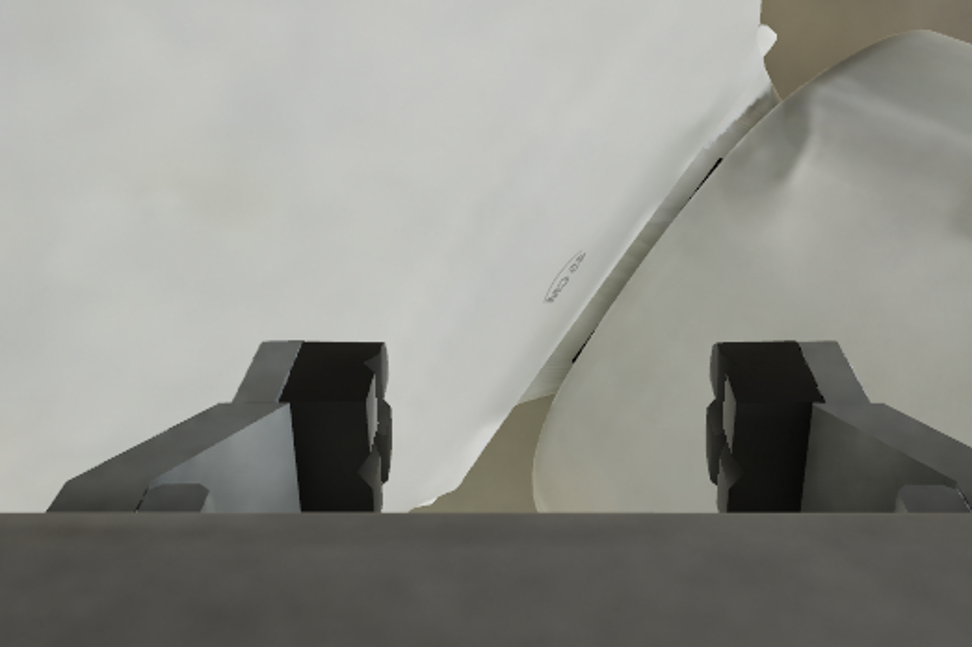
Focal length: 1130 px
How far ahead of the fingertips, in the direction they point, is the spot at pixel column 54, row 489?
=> 6 inches
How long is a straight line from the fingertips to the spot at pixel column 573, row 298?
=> 14 inches
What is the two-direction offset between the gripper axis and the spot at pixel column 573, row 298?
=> Right: 1 inch, down: 5 inches
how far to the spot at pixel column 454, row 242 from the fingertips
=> 10 inches
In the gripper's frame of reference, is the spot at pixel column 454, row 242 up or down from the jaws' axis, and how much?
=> Down: 3 inches
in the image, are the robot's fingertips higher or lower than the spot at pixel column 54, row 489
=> Higher
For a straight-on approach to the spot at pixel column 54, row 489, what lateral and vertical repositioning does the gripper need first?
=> Left: 6 inches, down: 5 inches
